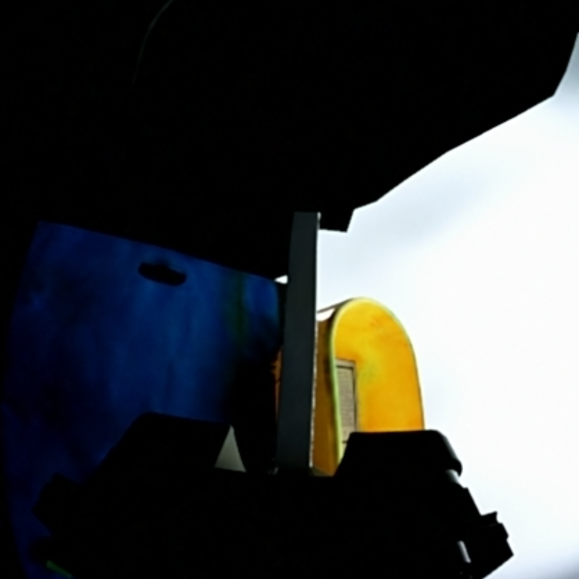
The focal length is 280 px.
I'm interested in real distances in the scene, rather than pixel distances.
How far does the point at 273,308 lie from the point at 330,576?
1.406 feet

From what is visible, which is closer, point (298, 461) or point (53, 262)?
point (298, 461)

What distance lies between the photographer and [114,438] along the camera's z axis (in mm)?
237

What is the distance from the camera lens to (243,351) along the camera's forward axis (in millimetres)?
384

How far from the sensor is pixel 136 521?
2.8 cm

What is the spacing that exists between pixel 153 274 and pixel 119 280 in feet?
0.152

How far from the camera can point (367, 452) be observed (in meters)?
0.040

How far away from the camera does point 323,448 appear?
10.65 inches

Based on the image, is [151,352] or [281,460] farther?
[151,352]

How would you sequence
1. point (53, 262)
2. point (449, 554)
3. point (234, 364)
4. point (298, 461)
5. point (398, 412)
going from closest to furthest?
point (449, 554) < point (298, 461) < point (53, 262) < point (234, 364) < point (398, 412)

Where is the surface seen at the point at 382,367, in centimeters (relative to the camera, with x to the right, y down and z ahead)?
(16.1, 13.4, 45.2)

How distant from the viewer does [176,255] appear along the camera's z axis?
0.370m

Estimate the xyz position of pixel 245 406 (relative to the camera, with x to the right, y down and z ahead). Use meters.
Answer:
(-0.060, 0.157, 0.354)

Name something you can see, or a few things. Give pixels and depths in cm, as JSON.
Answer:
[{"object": "box", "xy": [299, 359], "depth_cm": 13.5}]

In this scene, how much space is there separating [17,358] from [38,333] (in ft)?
0.127

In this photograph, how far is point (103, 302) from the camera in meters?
0.285

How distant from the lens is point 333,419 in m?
0.263

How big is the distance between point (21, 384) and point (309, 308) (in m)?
0.312
